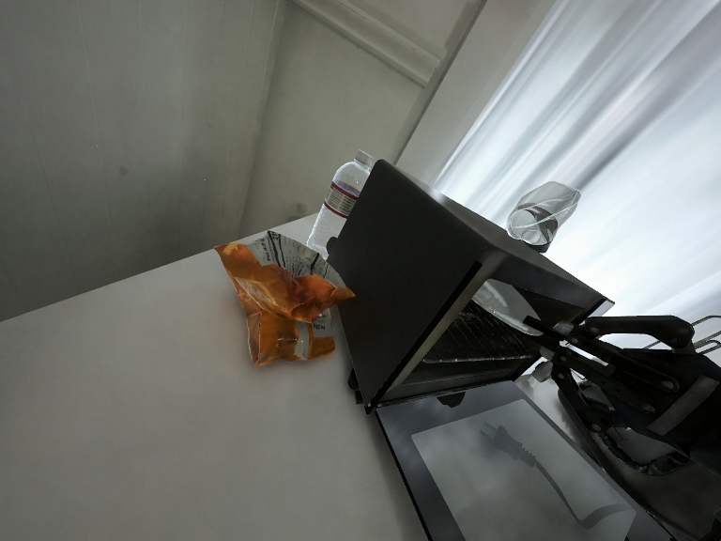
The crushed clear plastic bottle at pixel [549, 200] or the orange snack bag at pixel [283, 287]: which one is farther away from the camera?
The crushed clear plastic bottle.
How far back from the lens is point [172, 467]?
Approximately 13.5 centimetres.
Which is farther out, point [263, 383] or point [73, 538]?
Point [263, 383].
